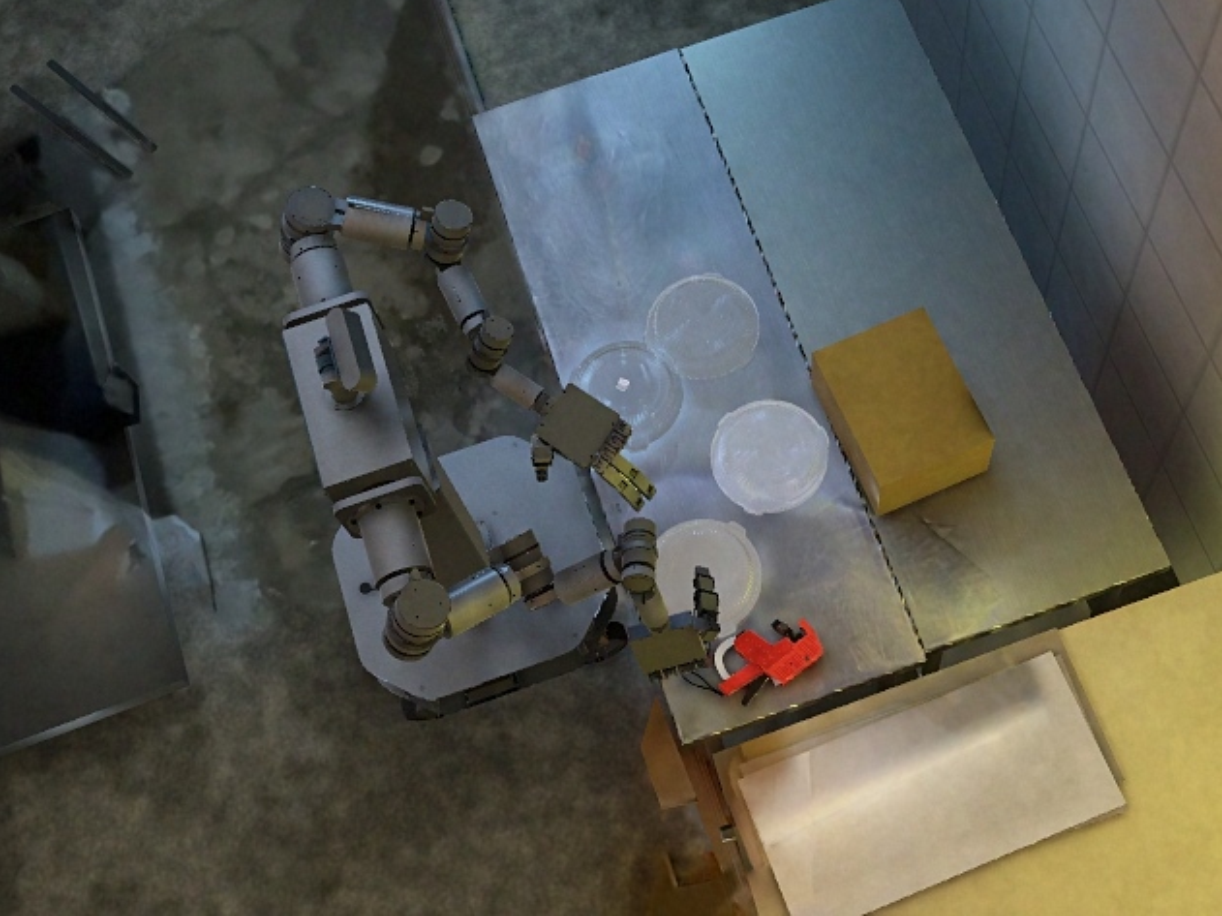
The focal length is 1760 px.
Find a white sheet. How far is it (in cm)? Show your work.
Position in the image: (866, 787)
Edge pixels: (769, 860), (1089, 728)
Size in pixels = √((1089 - 769)² + (860 - 728)²) = 346 px
Actual size ≈ 67.0 cm
Distance from the camera = focal length × actual size / size in pixels = 1760 × 67.0 / 346 = 340.8 cm
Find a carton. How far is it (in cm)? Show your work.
Position in the image: (901, 459)
Edge pixels: (862, 331), (942, 489)
Size in pixels = √((942 - 862)² + (489 - 331)²) = 177 px
Actual size ≈ 36.2 cm
Distance from the camera = focal length × actual size / size in pixels = 1760 × 36.2 / 177 = 360.0 cm
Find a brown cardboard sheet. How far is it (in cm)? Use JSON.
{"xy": [864, 707], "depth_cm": 346.5}
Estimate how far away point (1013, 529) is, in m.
3.58
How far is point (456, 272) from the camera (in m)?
3.40
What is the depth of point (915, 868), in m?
3.32
